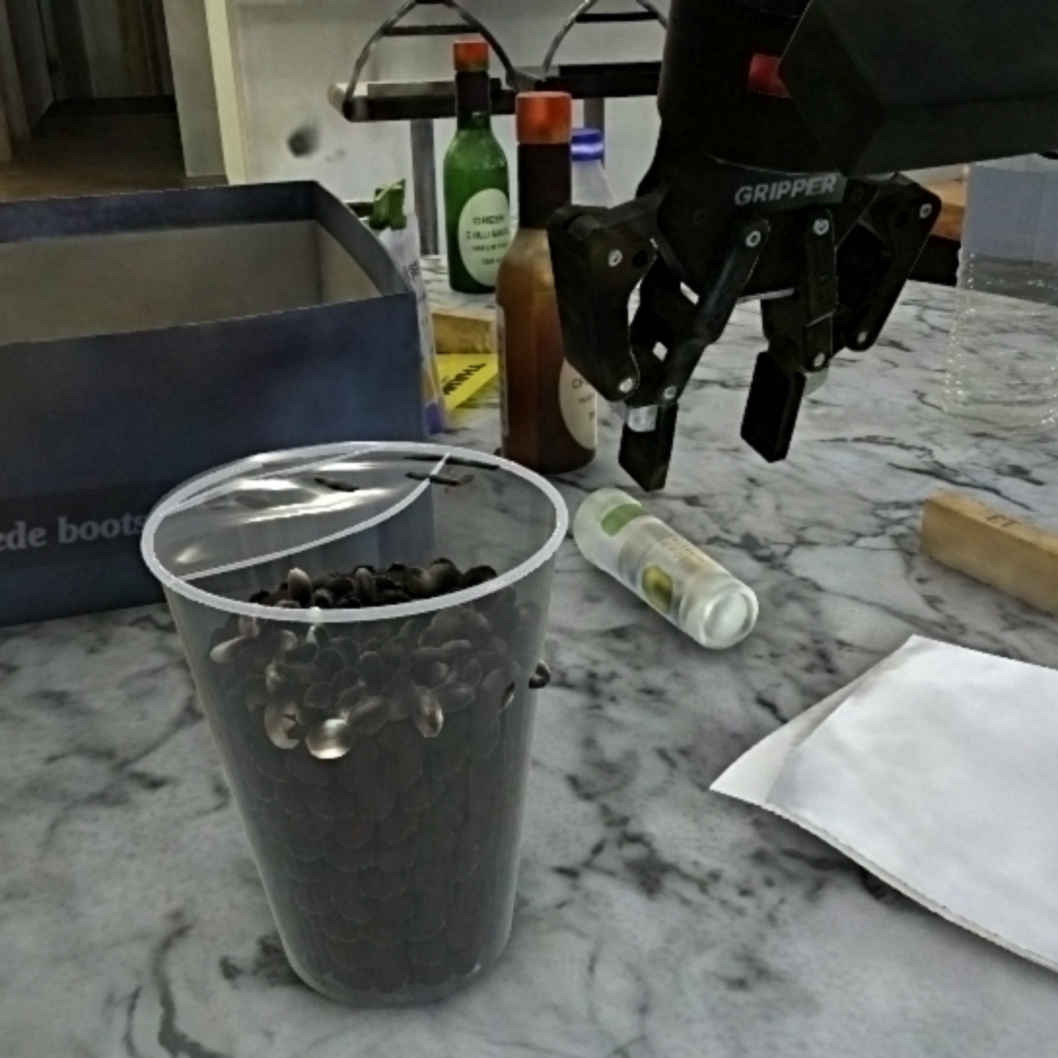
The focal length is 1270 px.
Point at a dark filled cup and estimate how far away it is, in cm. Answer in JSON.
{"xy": [409, 730], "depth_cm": 27.0}
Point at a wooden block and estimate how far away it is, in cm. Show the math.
Pixel: (1008, 559)
Edge pixels: (993, 585), (1020, 520)
Size in pixels = √((1020 − 993)² + (585 − 520)²) = 70 px
Actual size ≈ 2.8 cm
Distance = focal length × actual size / size in pixels = 1270 × 2.8 / 70 = 50.8 cm
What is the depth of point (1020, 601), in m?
0.506
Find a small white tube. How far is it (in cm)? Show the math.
Pixel: (695, 603)
Edge pixels: (642, 598), (686, 540)
Size in pixels = √((686 − 642)² + (598 − 540)²) = 73 px
Actual size ≈ 2.8 cm
Distance = focal length × actual size / size in pixels = 1270 × 2.8 / 73 = 48.7 cm
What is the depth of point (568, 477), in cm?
63.2
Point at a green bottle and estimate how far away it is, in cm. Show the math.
Pixel: (477, 148)
Edge pixels: (472, 72), (480, 295)
Size in pixels = √((480 − 472)² + (295 − 72)²) = 223 px
Actual size ≈ 15.6 cm
Distance = focal length × actual size / size in pixels = 1270 × 15.6 / 223 = 88.8 cm
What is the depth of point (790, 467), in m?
0.638
